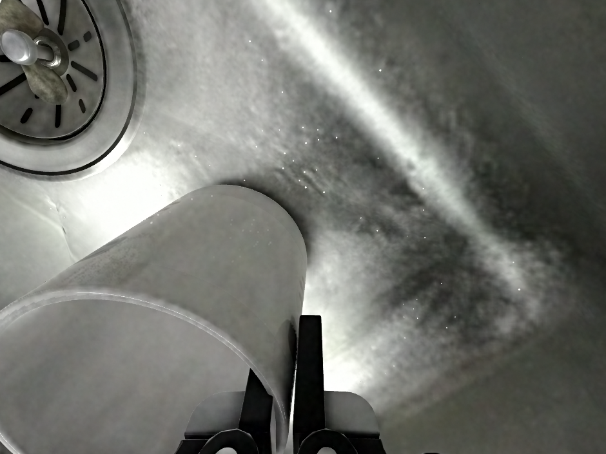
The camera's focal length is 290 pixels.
### Could you check if point (369, 192) is closer to the camera than 200 millimetres? Answer yes or no.
yes

### What is the distance between point (380, 451) and point (125, 250), measured point to point?
~76 millimetres

### how far apart point (173, 170) and point (371, 265)
~115 millimetres

### Which is closer to where the photo was taken from, point (68, 385) or point (380, 451)?
point (380, 451)

### Which object, point (594, 21) or point (173, 170), has more distance to the camera?
point (173, 170)

